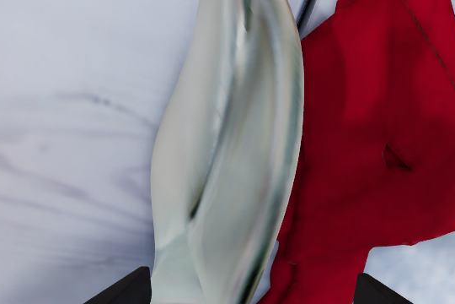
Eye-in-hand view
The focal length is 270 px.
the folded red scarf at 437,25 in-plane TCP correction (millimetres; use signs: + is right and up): (175, 112)
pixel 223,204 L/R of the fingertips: left
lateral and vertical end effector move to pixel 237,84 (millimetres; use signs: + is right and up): (-7, 69)
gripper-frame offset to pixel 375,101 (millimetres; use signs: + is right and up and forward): (110, 46, 163)
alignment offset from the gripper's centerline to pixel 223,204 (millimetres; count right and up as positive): (-13, 18)
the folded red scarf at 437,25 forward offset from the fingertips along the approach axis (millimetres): 198
